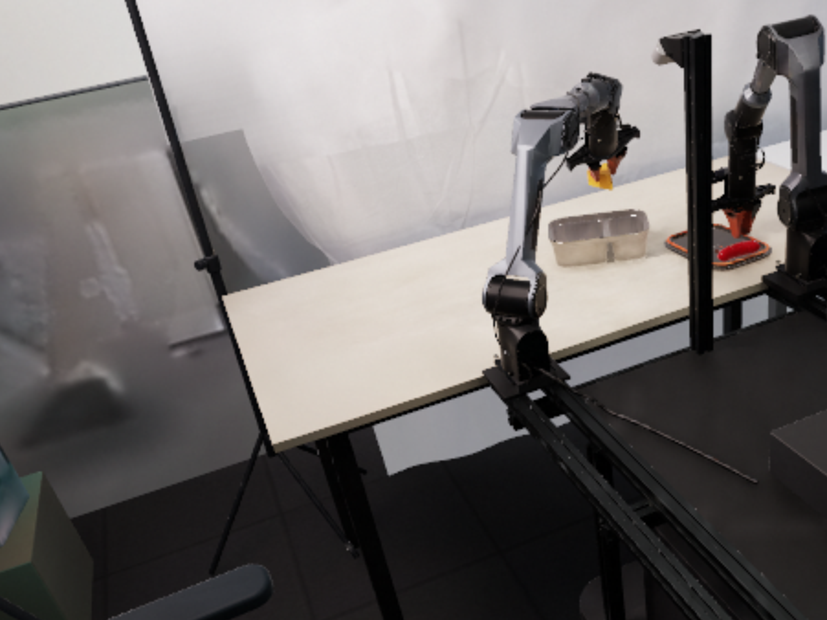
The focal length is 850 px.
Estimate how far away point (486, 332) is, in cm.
163.7
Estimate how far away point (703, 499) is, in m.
1.173
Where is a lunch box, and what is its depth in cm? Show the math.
Pixel: (631, 228)
Edges: (551, 243), (648, 232)
Size in the image = √((648 - 551)² + (243 - 232)²) = 98 px
True size ≈ 20.8 cm
Distance from the camera = focal length × true size / size in the image = 850 × 20.8 / 98 = 180.4 cm
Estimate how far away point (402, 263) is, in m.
1.989
